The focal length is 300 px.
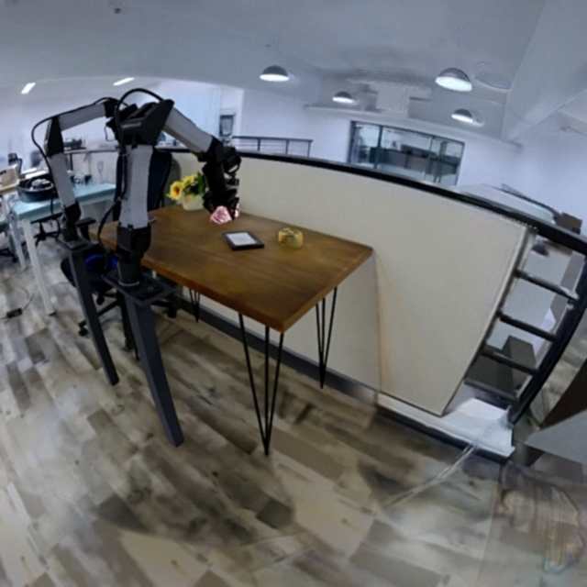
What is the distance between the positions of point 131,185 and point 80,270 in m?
0.619

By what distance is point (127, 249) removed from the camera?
2.124ft

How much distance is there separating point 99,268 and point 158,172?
615 millimetres

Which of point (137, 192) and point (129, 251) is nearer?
point (137, 192)

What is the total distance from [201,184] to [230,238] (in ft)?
1.660

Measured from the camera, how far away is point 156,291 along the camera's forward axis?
669mm

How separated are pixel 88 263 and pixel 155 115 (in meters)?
1.155

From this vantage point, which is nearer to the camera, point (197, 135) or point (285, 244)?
point (197, 135)

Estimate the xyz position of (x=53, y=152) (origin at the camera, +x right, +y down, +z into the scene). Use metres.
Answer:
(-0.788, -0.462, 0.702)

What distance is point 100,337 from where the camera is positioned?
1.145 metres

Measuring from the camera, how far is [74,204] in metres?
0.851

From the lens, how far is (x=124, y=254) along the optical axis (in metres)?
0.661

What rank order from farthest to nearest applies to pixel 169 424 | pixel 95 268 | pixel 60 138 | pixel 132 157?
pixel 95 268
pixel 169 424
pixel 60 138
pixel 132 157

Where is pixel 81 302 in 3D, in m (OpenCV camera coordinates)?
(-0.877, 0.036, 1.043)

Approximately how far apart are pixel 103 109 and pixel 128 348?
1206 millimetres

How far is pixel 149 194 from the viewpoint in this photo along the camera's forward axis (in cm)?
154.6

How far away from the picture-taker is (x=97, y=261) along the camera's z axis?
137.8cm

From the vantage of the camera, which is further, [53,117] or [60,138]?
[60,138]

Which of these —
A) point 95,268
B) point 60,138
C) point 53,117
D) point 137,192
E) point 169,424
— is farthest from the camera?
point 95,268

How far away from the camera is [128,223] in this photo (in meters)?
0.620

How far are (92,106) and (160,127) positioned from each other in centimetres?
51.6

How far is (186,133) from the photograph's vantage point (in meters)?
0.667

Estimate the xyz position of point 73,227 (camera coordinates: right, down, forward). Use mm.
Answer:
(-799, -239, 887)
